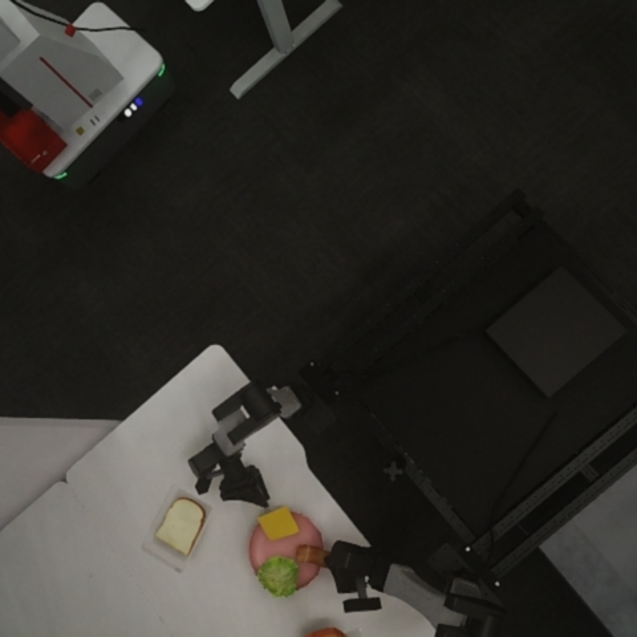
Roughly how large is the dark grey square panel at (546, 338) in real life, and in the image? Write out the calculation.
Physical span ~ 26.9 cm
Opposite edges: (513, 367), (595, 297)
Apparent span = sqrt((595 - 513)**2 + (367 - 297)**2) = 108 px
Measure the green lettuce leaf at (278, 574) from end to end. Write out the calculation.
Physical span ~ 10.2 cm
Opposite edges: (278, 556), (278, 596)
Apparent span = 596 - 556 = 40 px
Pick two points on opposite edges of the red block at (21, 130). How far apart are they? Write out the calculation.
Physical span ~ 18.7 cm
Opposite edges: (6, 145), (38, 114)
Apparent span = sqrt((38 - 6)**2 + (145 - 114)**2) = 45 px
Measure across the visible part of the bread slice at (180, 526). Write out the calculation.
Physical span ~ 13.5 cm
Opposite edges: (171, 545), (195, 501)
Apparent span = sqrt((195 - 171)**2 + (545 - 501)**2) = 50 px
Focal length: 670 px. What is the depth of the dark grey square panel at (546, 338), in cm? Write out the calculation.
Distance from the camera = focal length * physical span / apparent span = 670 * 26.9 / 108 = 166.9 cm
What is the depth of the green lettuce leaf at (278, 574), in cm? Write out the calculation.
Distance from the camera = focal length * physical span / apparent span = 670 * 10.2 / 40 = 170.8 cm
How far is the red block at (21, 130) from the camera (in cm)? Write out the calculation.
Distance from the camera = focal length * physical span / apparent span = 670 * 18.7 / 45 = 278.4 cm
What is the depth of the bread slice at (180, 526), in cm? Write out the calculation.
Distance from the camera = focal length * physical span / apparent span = 670 * 13.5 / 50 = 180.9 cm
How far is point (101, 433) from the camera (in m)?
1.91
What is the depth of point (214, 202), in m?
2.81
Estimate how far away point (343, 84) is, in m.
2.79
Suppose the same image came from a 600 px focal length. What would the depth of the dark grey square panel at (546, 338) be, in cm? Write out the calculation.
Distance from the camera = focal length * physical span / apparent span = 600 * 26.9 / 108 = 149.4 cm
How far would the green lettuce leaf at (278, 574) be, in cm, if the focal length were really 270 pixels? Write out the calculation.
Distance from the camera = focal length * physical span / apparent span = 270 * 10.2 / 40 = 68.8 cm
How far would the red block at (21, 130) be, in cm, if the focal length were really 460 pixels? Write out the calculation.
Distance from the camera = focal length * physical span / apparent span = 460 * 18.7 / 45 = 191.2 cm
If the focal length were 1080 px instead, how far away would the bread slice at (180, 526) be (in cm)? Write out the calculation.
Distance from the camera = focal length * physical span / apparent span = 1080 * 13.5 / 50 = 291.6 cm
